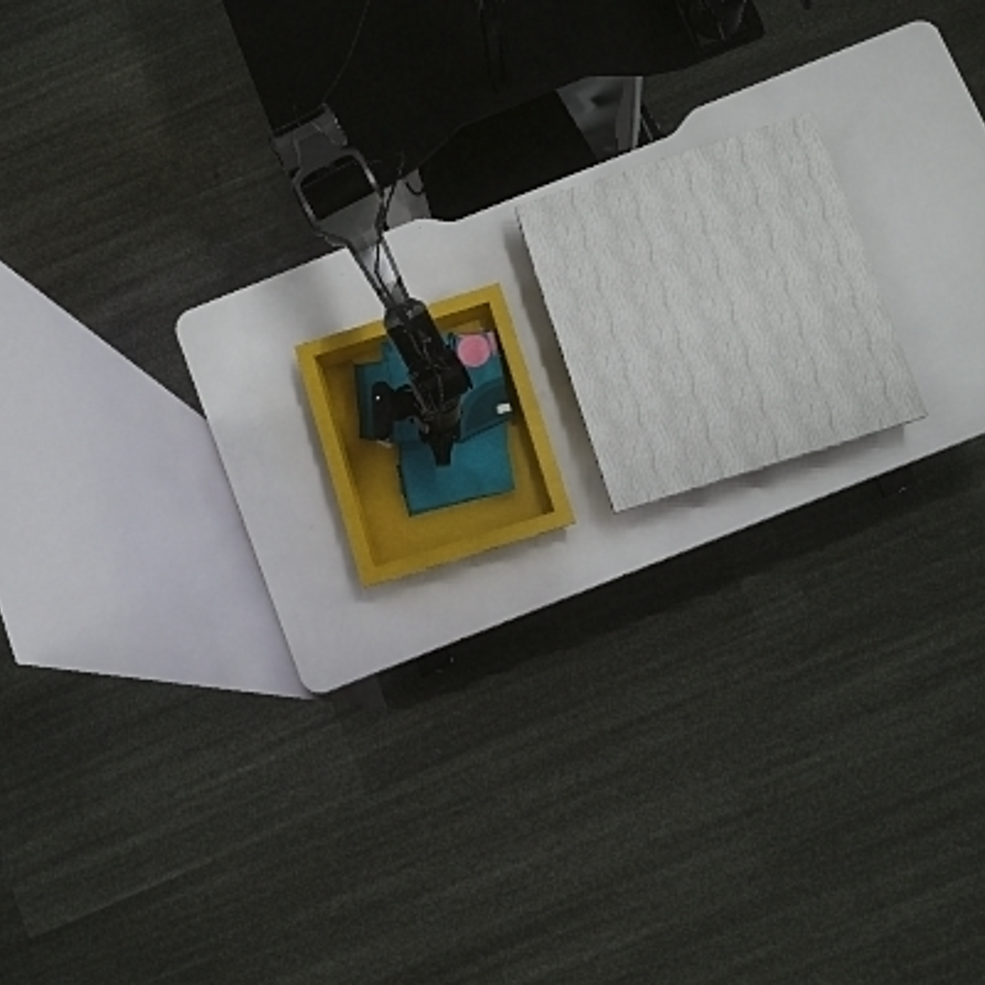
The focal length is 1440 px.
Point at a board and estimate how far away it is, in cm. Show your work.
Position in the image: (744, 267)
Opposite edges: (670, 157), (770, 464)
Span in the image = sqrt((770 - 670)^2 + (464 - 157)^2) = 323 px
Physical span: about 44.9 cm
Depth = focal length * physical span / span in the image = 1440 * 44.9 / 323 = 200.2 cm
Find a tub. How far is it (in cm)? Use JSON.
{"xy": [397, 535], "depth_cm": 202.5}
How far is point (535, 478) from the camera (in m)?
2.023
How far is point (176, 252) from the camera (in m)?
2.932
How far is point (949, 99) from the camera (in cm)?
207.4
